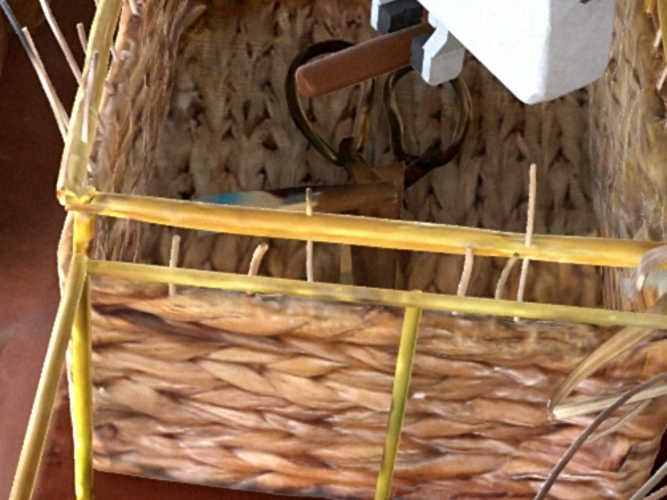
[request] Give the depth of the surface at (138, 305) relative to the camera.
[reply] 0.647 metres
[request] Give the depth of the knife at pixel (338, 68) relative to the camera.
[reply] 0.686 metres
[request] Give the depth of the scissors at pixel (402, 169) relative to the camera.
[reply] 0.842 metres
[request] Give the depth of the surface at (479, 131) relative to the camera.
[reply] 0.900 metres
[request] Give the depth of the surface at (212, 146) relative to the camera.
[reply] 0.877 metres
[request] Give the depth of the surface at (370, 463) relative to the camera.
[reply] 0.706 metres
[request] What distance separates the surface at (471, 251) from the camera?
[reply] 0.611 metres
